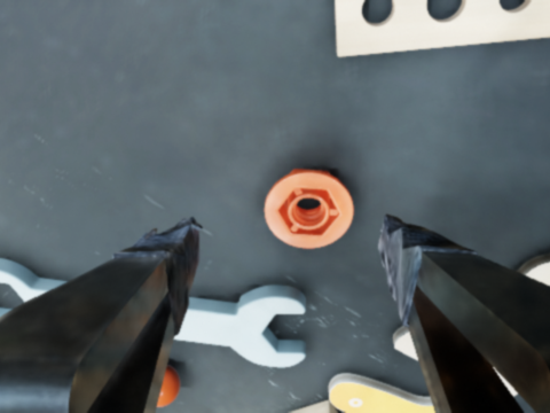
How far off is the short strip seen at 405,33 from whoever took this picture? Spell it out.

seventeen centimetres

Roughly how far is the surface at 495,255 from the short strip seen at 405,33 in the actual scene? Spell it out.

eleven centimetres

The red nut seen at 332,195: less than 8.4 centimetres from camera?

no

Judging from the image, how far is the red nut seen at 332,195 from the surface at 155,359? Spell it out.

ten centimetres

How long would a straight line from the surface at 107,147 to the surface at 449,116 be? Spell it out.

thirteen centimetres

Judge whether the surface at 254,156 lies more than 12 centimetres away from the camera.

yes

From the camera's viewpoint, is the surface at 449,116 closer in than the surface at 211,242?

yes

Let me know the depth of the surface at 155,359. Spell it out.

twelve centimetres

